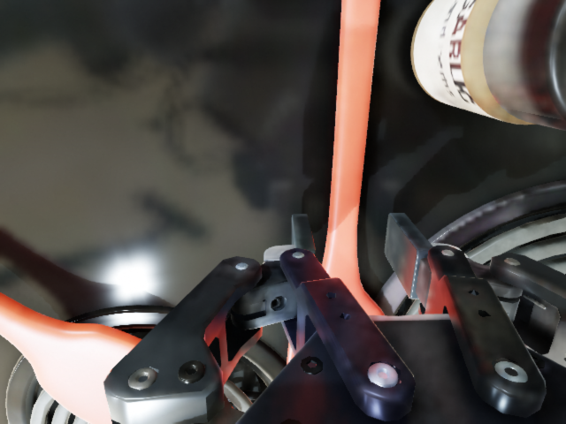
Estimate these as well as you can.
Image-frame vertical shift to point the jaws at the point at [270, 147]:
Up
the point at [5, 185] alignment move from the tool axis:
Left by 16 cm and up by 2 cm
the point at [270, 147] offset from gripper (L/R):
Left by 3 cm
